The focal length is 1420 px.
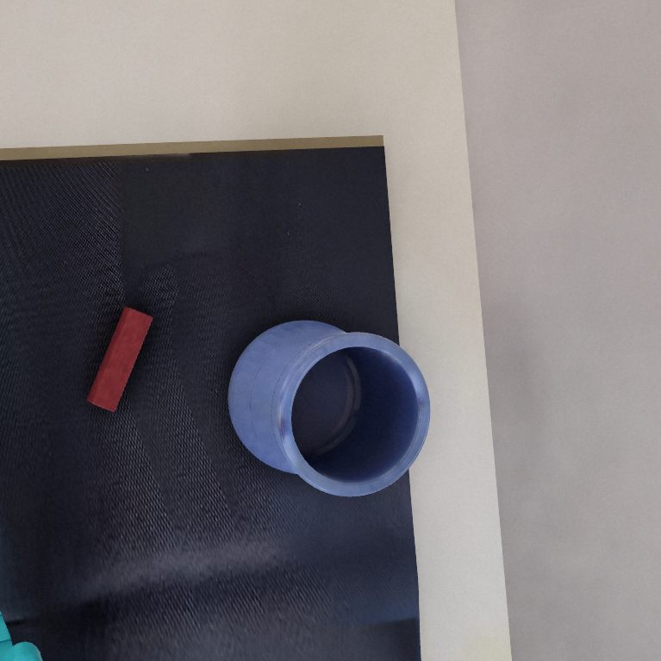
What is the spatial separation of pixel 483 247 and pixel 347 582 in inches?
6.72

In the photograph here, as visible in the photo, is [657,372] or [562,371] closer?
[657,372]

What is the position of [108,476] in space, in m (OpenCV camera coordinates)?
(-0.097, 0.064, 0.622)

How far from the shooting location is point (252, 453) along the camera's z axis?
2.119 feet

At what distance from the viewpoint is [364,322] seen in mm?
661

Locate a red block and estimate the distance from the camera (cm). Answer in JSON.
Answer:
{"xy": [105, 377], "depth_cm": 60.6}

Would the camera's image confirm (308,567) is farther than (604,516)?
Yes

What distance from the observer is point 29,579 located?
2.011 feet

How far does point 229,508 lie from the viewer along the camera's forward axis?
64.4 centimetres

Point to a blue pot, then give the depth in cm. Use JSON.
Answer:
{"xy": [300, 374], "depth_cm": 57.1}

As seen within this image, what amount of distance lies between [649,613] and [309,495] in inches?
6.48

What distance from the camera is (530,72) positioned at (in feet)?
2.003

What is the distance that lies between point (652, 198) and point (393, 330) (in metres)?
0.166

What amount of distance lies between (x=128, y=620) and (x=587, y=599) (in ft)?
0.668

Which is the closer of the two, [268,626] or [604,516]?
[604,516]

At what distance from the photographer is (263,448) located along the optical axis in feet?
2.009

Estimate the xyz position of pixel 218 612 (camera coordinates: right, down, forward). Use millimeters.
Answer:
(-51, 128, 646)

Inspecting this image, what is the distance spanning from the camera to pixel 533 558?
67.0cm

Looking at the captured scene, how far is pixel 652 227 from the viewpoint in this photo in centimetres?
54.2
